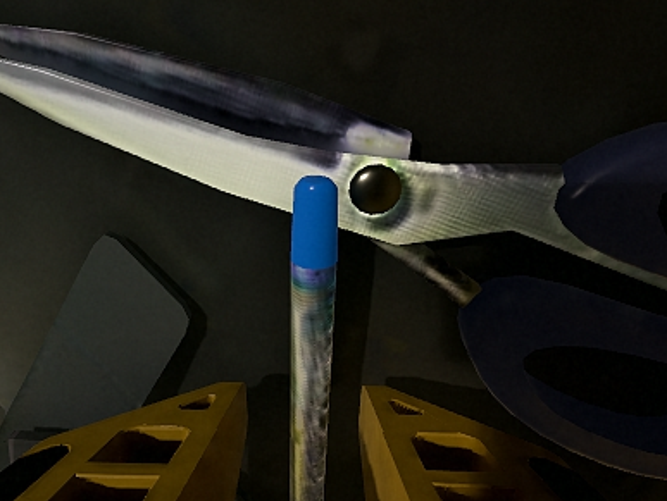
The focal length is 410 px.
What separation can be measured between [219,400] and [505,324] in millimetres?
57

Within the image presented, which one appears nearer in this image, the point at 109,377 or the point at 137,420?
the point at 137,420

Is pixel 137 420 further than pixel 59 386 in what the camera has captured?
No

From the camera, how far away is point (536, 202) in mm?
74

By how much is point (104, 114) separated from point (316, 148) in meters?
0.036

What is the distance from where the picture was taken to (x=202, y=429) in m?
0.066

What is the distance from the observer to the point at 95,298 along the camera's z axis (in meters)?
0.085

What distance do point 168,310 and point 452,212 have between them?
62mm

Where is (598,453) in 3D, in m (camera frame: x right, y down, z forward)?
(0.060, 0.046, 0.097)

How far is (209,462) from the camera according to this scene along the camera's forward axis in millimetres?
63

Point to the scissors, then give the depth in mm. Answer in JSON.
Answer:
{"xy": [569, 209], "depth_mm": 72}

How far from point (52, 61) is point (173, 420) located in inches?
2.52

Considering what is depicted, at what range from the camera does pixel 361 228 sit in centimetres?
7.6

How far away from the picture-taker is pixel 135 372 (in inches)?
3.61

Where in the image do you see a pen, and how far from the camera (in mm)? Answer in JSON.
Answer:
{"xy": [311, 269], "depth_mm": 71}

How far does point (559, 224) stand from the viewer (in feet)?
0.250

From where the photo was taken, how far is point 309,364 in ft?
0.265

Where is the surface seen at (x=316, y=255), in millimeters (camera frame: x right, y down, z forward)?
(-3, 1, 70)

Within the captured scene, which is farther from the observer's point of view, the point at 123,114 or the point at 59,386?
the point at 59,386
